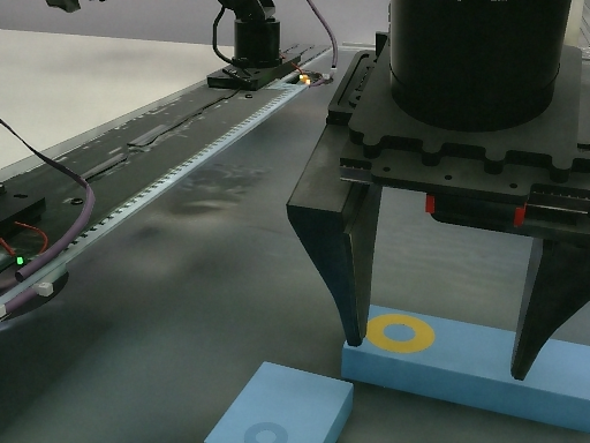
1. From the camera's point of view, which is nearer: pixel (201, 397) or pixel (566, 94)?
pixel (566, 94)
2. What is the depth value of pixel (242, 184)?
21.5 inches
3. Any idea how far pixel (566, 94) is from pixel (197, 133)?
19.1 inches
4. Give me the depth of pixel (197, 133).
26.6 inches
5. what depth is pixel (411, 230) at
18.4 inches
